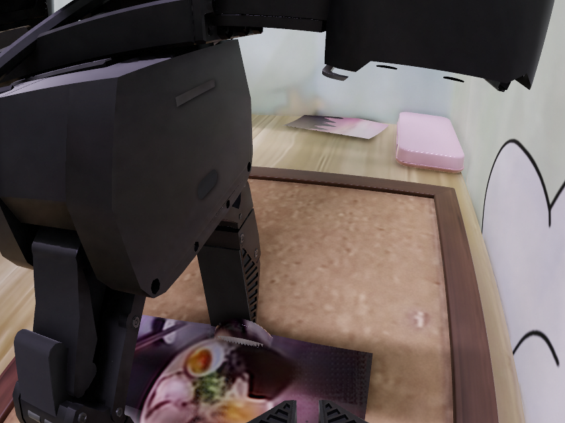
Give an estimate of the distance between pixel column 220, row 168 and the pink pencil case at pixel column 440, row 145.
roughly 43.7 cm
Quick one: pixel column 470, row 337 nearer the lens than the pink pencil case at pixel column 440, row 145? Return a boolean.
true
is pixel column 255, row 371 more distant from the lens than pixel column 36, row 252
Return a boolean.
true
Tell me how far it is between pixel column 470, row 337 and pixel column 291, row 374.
roughly 11.2 cm
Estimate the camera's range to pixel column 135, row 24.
roughly 8.0 cm
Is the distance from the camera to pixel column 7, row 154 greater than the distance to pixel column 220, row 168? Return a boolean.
false
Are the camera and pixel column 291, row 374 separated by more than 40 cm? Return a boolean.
false
